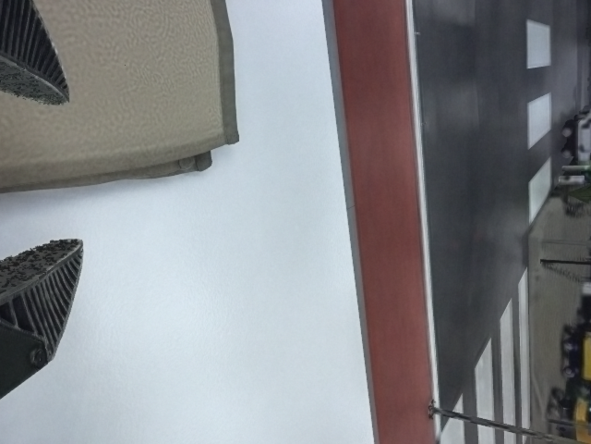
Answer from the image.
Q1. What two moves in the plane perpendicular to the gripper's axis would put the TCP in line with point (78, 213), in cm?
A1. 3.4 cm to the left; 2.4 cm down

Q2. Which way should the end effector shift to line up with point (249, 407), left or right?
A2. Right

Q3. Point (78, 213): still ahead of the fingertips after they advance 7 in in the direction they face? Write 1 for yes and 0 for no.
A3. 0

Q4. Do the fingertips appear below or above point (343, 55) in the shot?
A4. Below

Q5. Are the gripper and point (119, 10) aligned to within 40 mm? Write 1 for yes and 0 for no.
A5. 0

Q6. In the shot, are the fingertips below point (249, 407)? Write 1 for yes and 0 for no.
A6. 0

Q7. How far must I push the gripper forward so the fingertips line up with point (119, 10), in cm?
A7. 7.9 cm

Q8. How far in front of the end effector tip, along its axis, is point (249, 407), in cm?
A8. 19.5 cm

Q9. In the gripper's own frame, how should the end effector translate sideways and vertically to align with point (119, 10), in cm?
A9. 0.6 cm to the left; 8.2 cm up

